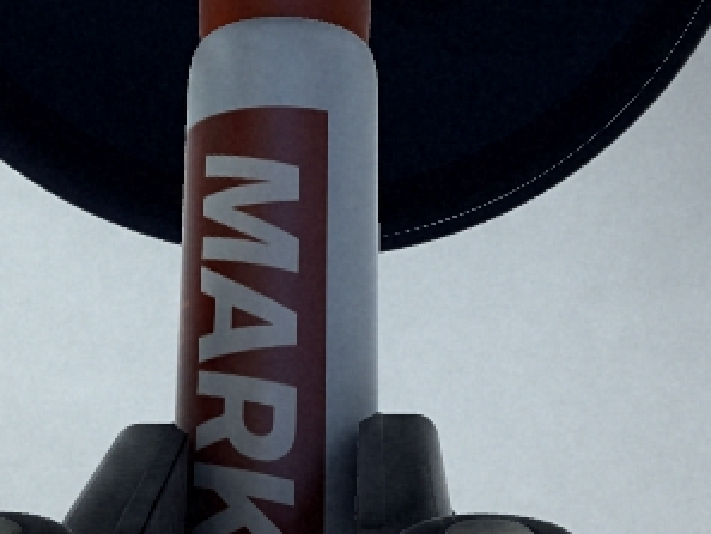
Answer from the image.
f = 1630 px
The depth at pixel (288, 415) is 12.6cm.
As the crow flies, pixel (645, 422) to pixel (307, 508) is 19.1cm.
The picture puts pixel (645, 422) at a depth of 30.6cm.
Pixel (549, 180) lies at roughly 18.2cm from the camera.
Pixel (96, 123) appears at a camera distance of 19.3cm.
